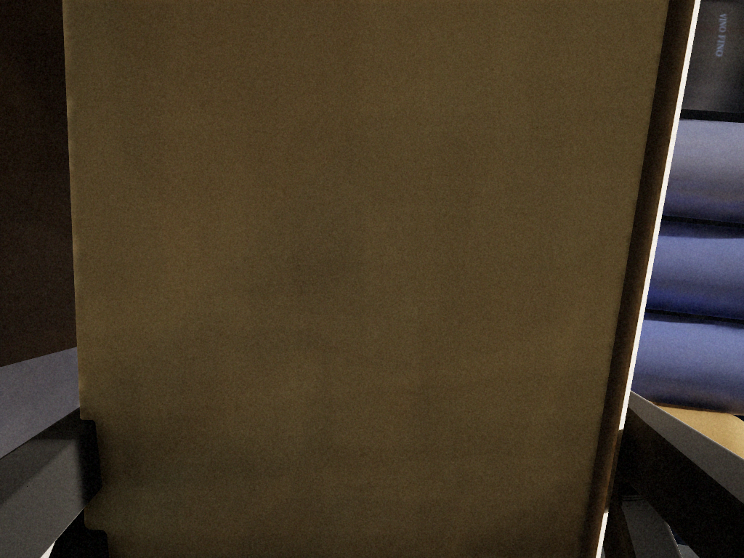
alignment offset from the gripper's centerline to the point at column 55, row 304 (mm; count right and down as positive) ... [-83, 36]
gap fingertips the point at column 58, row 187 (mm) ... 127
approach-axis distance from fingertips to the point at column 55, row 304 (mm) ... 88
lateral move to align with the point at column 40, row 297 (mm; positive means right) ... -84
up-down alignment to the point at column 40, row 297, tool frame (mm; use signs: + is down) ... 30
